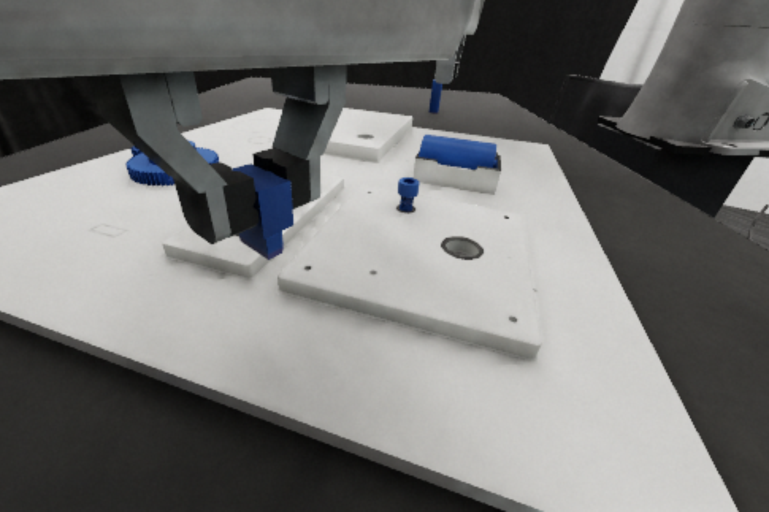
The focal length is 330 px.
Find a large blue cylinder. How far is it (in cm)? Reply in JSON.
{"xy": [470, 157], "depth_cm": 25.2}
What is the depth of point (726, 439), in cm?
11.2
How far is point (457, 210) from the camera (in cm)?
21.0
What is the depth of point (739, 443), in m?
0.111
